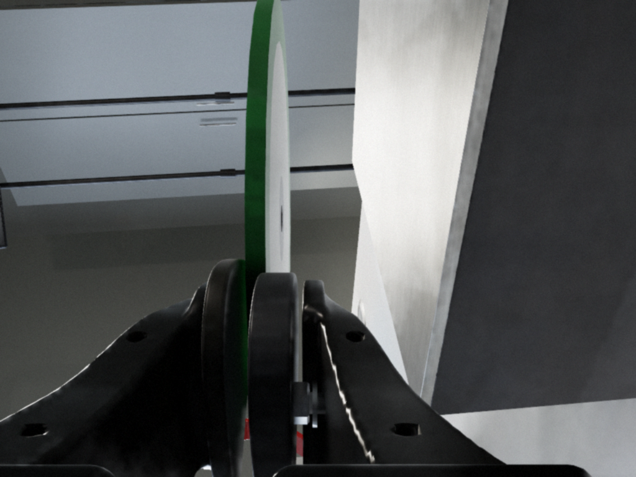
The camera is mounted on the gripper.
Work out how far the green disc at (267, 186) is from the camera's viewpoint.
(A) 9 cm
(B) 6 cm
(C) 4 cm
(D) 14 cm
=> D
How far do you reckon the surface at (576, 446) is from the green disc at (267, 186)?
(A) 11 cm
(B) 39 cm
(C) 16 cm
(D) 25 cm
=> D
What's the z-distance of the surface at (225, 307) from the camera?
(A) 11 cm
(B) 2 cm
(C) 23 cm
(D) 5 cm
=> A
Which one is deeper in the image, the surface at (574, 300) or the surface at (358, 433)?
(A) the surface at (358, 433)
(B) the surface at (574, 300)
=> B
What's the range from the camera to the surface at (576, 446)?
(A) 16 cm
(B) 65 cm
(C) 32 cm
=> C
Give me the range from the camera to the surface at (617, 468).
(A) 47 cm
(B) 28 cm
=> B
